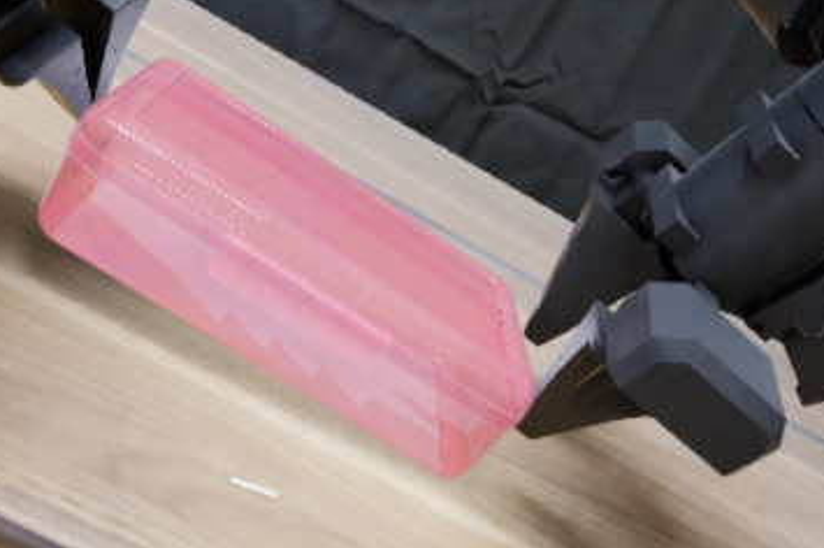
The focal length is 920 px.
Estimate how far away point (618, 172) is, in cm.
40.8
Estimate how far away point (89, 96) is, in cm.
35.2
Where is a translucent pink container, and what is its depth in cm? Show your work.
Position in the image: (170, 172)
Edge pixels: (75, 125), (531, 406)
Size in pixels = √((531 − 75)² + (406 − 125)²) = 536 px
True size ≈ 19.8 cm
Depth = focal length × true size / size in pixels = 920 × 19.8 / 536 = 34.0 cm
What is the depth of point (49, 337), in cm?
32.9
